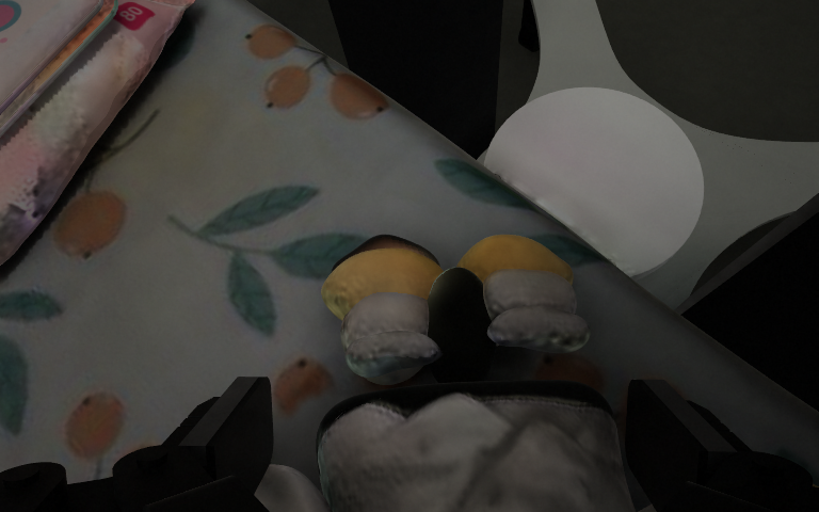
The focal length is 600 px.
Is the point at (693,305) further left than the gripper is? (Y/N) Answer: N
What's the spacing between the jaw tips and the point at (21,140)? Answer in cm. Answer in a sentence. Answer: Measured from the fingertips, the point at (21,140) is 18.3 cm away.
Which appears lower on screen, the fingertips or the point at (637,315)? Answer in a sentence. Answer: In the frame, the fingertips appear lower than the point at (637,315).
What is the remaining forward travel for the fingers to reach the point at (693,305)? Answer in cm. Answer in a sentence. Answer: The forward offset of the point at (693,305) from the gripper's fingertips along the tool axis is 30.3 cm.
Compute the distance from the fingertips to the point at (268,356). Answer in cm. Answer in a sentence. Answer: Right now, the point at (268,356) is 8.7 cm from the gripper tips.
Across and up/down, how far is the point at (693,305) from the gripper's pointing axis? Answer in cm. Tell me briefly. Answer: It's 19.4 cm to the right and 5.1 cm down.
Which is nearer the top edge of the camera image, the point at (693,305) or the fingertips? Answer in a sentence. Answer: The point at (693,305) is nearer the top of the camera image than the fingertips.
